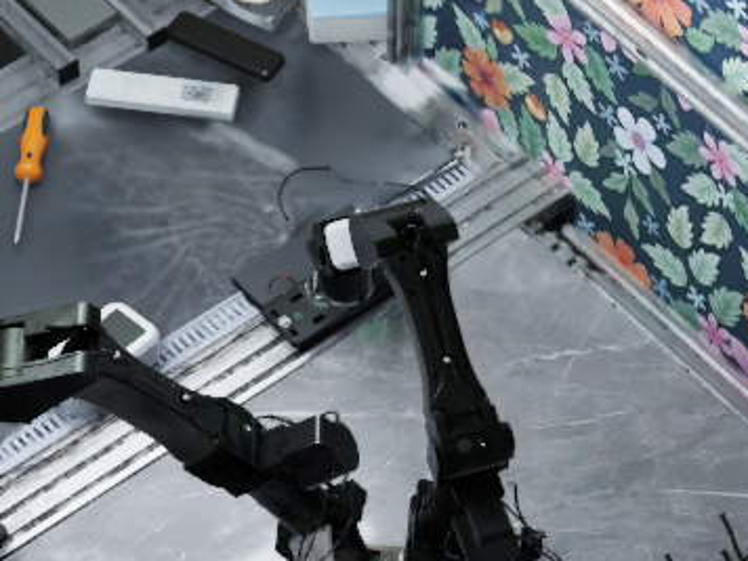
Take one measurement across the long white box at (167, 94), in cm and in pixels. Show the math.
Actual size ≈ 18.6 cm
Opposite edges: (88, 85), (237, 103)
Size in the image = √((237 − 88)² + (103 − 85)²) = 150 px
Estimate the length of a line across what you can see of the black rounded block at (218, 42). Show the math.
Actual size ≈ 15.8 cm
Opposite edges: (170, 21), (279, 70)
Size in the image = √((279 − 170)² + (70 − 21)²) = 120 px
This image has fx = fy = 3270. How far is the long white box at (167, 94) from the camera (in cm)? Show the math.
Distance = focal length × actual size / size in the image = 3270 × 18.6 / 150 = 405.5 cm
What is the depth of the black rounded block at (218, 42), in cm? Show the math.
Distance = focal length × actual size / size in the image = 3270 × 15.8 / 120 = 430.6 cm
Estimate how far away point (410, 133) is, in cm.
407.7
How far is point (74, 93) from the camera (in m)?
4.08
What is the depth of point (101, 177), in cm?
399.4
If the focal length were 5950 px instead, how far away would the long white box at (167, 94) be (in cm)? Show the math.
Distance = focal length × actual size / size in the image = 5950 × 18.6 / 150 = 737.8 cm
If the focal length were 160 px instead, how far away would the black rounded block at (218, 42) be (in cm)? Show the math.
Distance = focal length × actual size / size in the image = 160 × 15.8 / 120 = 21.1 cm
